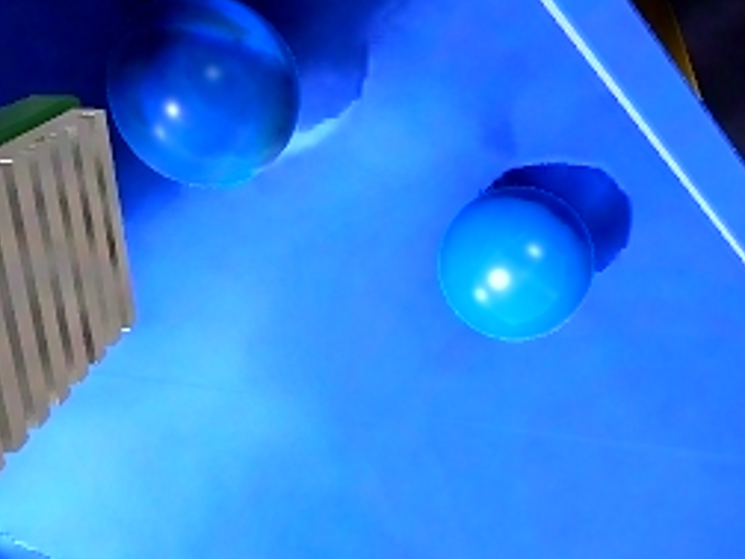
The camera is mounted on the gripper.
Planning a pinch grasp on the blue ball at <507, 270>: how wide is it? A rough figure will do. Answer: Roughly 6 cm.
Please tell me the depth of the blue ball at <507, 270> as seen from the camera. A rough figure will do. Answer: Looks like 43 cm.
